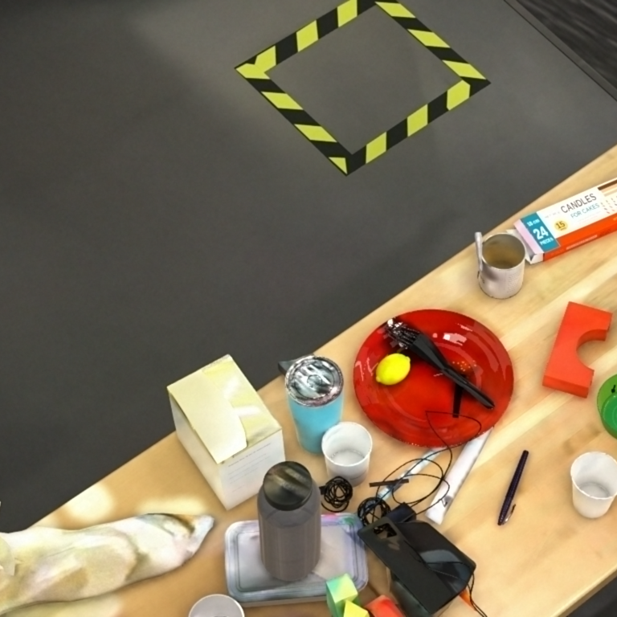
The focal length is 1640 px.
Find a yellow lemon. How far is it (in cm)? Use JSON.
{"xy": [390, 365], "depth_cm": 266.1}
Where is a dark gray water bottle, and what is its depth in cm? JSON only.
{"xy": [291, 482], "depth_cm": 227.1}
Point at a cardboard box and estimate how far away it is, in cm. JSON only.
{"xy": [203, 421], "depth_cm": 249.1}
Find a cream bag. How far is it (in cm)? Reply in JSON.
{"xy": [20, 556], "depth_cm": 250.6}
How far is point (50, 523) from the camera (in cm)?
258.7
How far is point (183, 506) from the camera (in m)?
2.591
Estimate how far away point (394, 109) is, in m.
4.341
